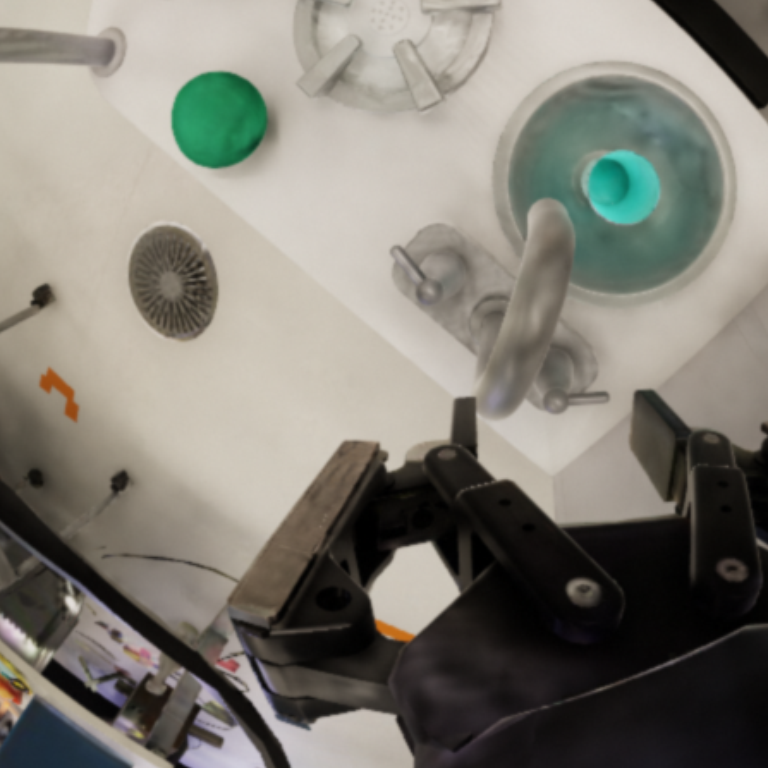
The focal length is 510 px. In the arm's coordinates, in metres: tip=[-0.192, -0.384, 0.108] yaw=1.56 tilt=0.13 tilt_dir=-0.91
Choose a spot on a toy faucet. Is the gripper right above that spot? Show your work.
Toy faucet: pixel (535, 308)
Spot straight below the gripper: (536, 281)
Offset right in the image: about -0.006 m
Offset up in the image: about 0.032 m (measured in the arm's xy plane; from this camera angle, the point appears below the landing spot)
Image right, in the arm's axes = (cos(yaw), sin(yaw)) = (cos(1.56), sin(1.56)) = (0.011, 1.000)
Image up, in the arm's axes = (-sin(yaw), cos(yaw)) = (-1.000, 0.011)
Move = offset right * image right + offset up * image up = -0.006 * (0.011, 1.000) + 0.032 * (-1.000, 0.011) = (-0.032, -0.006) m
Goal = tip + move = (-0.192, -0.384) + (-0.032, -0.006) = (-0.224, -0.390) m
Distance to move = sqrt((-0.032)^2 + (-0.006)^2) = 0.033 m
Lined up (within 0.02 m)? 0.033 >= 0.02, so no
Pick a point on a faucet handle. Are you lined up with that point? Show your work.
Faucet handle: pixel (550, 380)
Spot straight below the gripper: (536, 281)
Offset right in the image: about 0.009 m
Offset up in the image: about -0.050 m
Image right, in the arm's axes = (cos(yaw), sin(yaw)) = (cos(1.56), sin(1.56)) = (0.011, 1.000)
Image up, in the arm's axes = (-sin(yaw), cos(yaw)) = (-1.000, 0.011)
Move = offset right * image right + offset up * image up = 0.009 * (0.011, 1.000) + (-0.050) * (-1.000, 0.011) = (0.050, 0.008) m
Goal = tip + move = (-0.192, -0.384) + (0.050, 0.008) = (-0.142, -0.376) m
Distance to move = sqrt(0.050^2 + 0.008^2) = 0.051 m
Lined up (within 0.02 m)? 0.051 >= 0.02, so no
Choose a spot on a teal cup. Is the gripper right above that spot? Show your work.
Teal cup: pixel (619, 172)
Spot straight below the gripper: (536, 281)
Offset right in the image: about 0.066 m
Offset up in the image: about 0.074 m
Image right, in the arm's axes = (cos(yaw), sin(yaw)) = (cos(1.56), sin(1.56)) = (0.011, 1.000)
Image up, in the arm's axes = (-sin(yaw), cos(yaw)) = (-1.000, 0.011)
Move = offset right * image right + offset up * image up = 0.066 * (0.011, 1.000) + 0.074 * (-1.000, 0.011) = (-0.073, 0.067) m
Goal = tip + move = (-0.192, -0.384) + (-0.073, 0.067) = (-0.265, -0.317) m
Distance to move = sqrt((-0.073)^2 + 0.067^2) = 0.099 m
Lined up (within 0.02 m)? 0.099 >= 0.02, so no
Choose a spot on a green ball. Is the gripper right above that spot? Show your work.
Green ball: pixel (229, 114)
Spot straight below the gripper: (536, 281)
Offset right in the image: about -0.179 m
Offset up in the image: about 0.125 m
Image right, in the arm's axes = (cos(yaw), sin(yaw)) = (cos(1.56), sin(1.56)) = (0.011, 1.000)
Image up, in the arm's axes = (-sin(yaw), cos(yaw)) = (-1.000, 0.011)
Move = offset right * image right + offset up * image up = -0.179 * (0.011, 1.000) + 0.125 * (-1.000, 0.011) = (-0.127, -0.178) m
Goal = tip + move = (-0.192, -0.384) + (-0.127, -0.178) = (-0.319, -0.562) m
Distance to move = sqrt((-0.127)^2 + (-0.178)^2) = 0.219 m
Lined up (within 0.02 m)? 0.219 >= 0.02, so no
